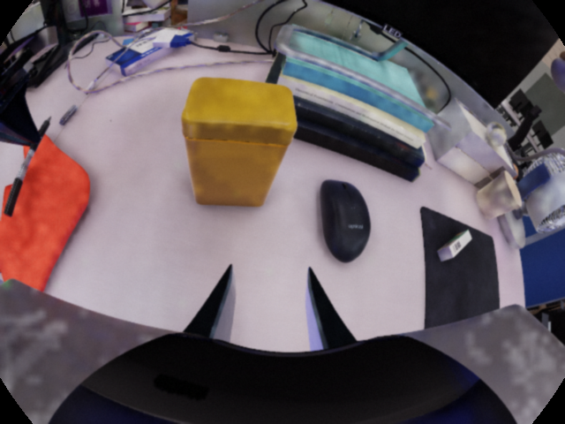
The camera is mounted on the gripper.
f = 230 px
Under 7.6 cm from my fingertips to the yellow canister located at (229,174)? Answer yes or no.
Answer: No
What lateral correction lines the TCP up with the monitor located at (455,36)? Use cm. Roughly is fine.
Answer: 26 cm to the right
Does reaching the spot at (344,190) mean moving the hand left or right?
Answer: Right
